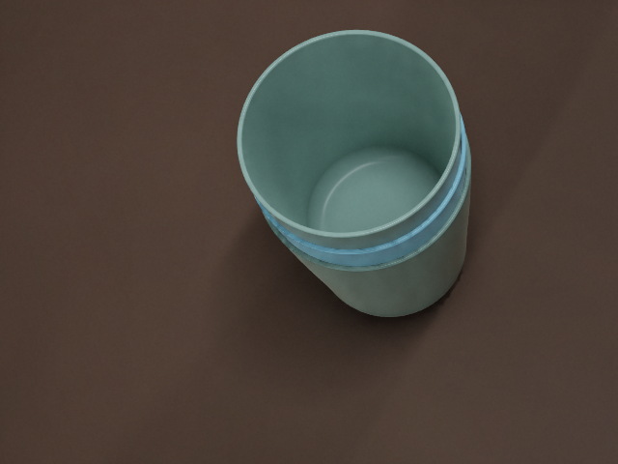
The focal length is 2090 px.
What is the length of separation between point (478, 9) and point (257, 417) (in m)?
0.190

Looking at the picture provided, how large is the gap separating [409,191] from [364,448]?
9.8cm

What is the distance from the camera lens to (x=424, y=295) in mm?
780

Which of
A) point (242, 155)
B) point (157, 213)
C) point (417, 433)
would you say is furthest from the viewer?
point (157, 213)

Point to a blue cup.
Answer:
(363, 254)

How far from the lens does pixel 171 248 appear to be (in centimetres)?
83.2

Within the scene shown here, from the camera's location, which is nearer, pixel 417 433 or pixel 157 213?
pixel 417 433

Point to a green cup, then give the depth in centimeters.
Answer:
[385,284], 74.5 centimeters

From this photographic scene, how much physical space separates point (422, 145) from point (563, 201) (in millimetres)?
70

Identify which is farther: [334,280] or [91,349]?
[91,349]

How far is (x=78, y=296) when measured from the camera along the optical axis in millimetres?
832

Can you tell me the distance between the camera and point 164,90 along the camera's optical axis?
0.859 m

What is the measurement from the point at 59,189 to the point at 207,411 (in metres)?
0.116

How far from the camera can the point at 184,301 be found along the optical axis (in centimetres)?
82.3

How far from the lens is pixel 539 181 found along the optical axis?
817mm

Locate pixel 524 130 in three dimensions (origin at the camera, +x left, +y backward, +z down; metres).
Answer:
(-0.085, -0.826, -0.040)

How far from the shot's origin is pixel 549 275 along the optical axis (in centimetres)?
80.2

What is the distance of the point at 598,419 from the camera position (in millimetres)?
778

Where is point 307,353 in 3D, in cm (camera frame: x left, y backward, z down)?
(0.1, -80.7, 4.7)
